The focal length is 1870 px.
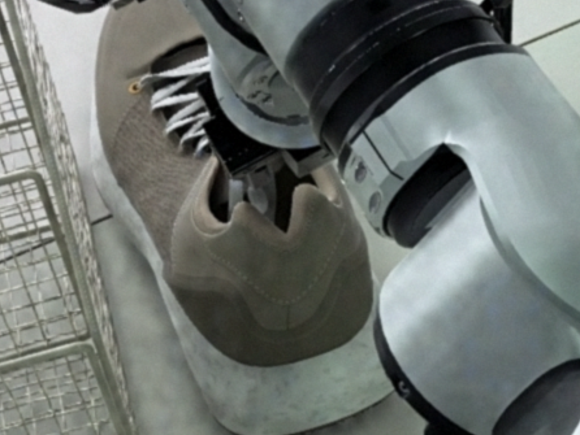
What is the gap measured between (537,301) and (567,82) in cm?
47.3

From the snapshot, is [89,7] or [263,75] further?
[89,7]

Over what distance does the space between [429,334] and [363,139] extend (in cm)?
6.1

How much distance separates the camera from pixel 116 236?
923 mm

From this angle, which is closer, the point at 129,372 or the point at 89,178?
the point at 129,372

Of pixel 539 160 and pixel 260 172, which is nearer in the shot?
pixel 539 160

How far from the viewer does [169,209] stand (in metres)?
0.844

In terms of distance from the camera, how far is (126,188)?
2.911 feet

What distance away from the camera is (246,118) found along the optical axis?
0.686m

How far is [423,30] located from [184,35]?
39.0cm

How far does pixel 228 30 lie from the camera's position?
1.950 ft

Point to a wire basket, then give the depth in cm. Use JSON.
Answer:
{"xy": [50, 139], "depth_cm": 75.0}

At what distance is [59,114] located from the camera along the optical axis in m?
0.902

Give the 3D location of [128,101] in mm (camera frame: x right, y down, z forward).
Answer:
(-78, -56, 908)

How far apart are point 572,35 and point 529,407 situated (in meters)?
0.502

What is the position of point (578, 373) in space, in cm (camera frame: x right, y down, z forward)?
(7.6, 4.1, 49.2)

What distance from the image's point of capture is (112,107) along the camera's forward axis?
91.2 cm

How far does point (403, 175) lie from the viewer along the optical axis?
53.1 centimetres
